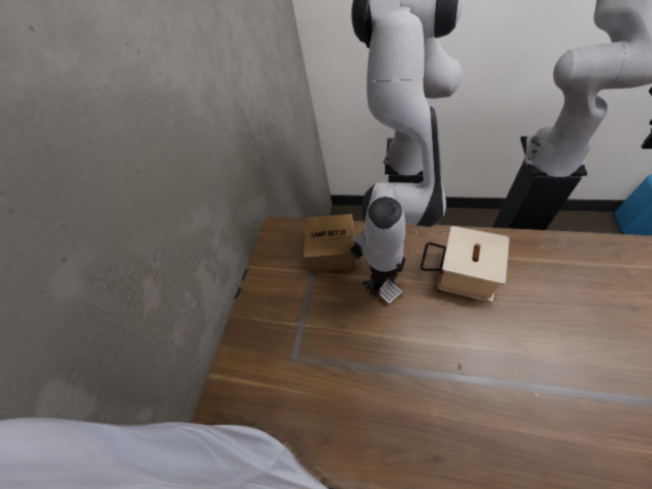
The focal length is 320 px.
measured distance the cardboard box at <332, 245> to the wooden box at <491, 256>:
429 mm
viewer distance to the cardboard box at <332, 245>:
945 mm
the spot at <232, 423> / the spot at <107, 375> distance:
347 mm
the wooden box at <491, 256> distance from viewpoint:
825 mm
measured distance the spot at <387, 282> to the spot at <95, 209>:
711 mm
larger camera distance the spot at <95, 209> or the spot at <645, 55>:
the spot at <645, 55>
direct distance the spot at <650, 436>–the spot at <645, 55>:
884 mm
